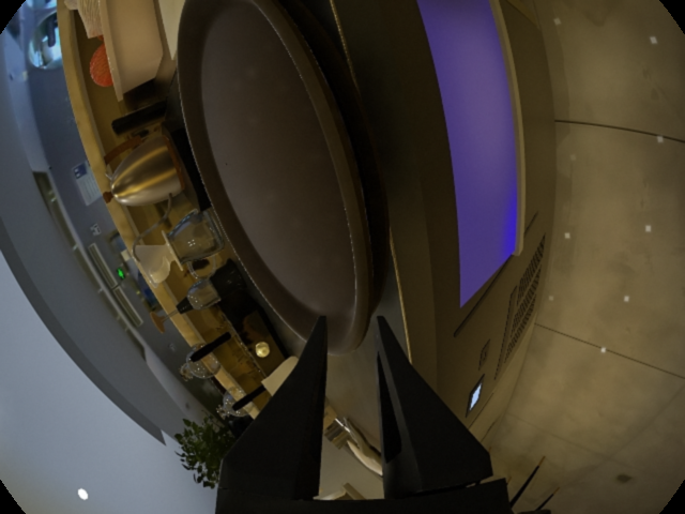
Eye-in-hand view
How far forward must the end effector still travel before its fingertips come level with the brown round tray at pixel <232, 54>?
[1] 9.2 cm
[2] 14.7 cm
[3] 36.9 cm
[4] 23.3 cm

[2]

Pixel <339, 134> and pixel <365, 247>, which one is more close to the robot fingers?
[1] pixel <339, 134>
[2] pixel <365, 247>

[2]

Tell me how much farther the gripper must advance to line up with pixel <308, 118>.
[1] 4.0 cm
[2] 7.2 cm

[2]

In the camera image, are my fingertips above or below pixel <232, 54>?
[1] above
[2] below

[2]

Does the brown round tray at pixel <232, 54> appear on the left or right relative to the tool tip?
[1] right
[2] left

[2]

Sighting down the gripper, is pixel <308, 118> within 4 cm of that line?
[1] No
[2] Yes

[1]

